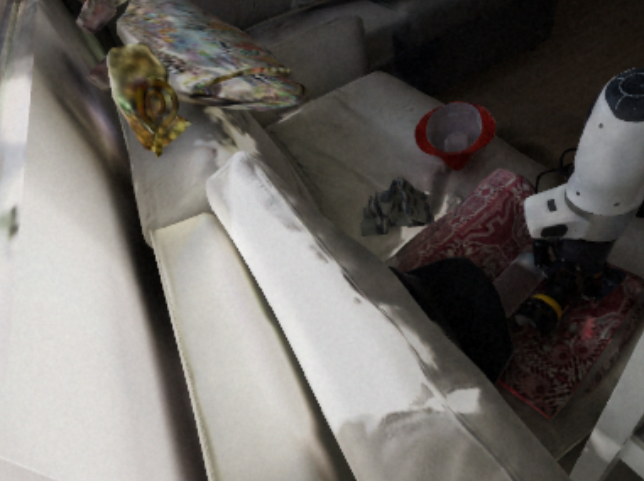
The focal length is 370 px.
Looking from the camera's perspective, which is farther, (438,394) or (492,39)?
(492,39)

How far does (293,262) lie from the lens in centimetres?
45.4

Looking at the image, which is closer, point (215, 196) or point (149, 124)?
point (215, 196)

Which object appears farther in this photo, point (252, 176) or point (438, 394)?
point (252, 176)

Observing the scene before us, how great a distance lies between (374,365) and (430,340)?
0.081 meters

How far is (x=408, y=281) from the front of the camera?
0.507m

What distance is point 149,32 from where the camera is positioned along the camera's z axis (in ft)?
2.954

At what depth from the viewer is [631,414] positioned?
28.2 cm

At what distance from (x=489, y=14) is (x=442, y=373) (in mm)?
2216

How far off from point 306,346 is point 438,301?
0.751 feet

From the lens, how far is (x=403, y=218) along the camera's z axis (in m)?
0.936

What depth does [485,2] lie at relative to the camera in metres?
1.905

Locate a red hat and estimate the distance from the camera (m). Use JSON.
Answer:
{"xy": [469, 120], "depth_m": 1.077}

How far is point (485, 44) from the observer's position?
2.068 metres

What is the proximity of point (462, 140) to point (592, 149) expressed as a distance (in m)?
0.714

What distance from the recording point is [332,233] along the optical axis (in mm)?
498

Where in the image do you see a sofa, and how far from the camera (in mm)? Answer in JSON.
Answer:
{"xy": [392, 377], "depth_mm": 324}

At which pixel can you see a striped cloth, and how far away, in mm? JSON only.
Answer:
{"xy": [377, 211], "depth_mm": 953}

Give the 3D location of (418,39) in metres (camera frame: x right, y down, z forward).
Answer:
(0.493, -0.928, 1.890)

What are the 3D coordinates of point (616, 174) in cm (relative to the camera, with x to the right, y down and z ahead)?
(31.9, -6.9, 36.9)
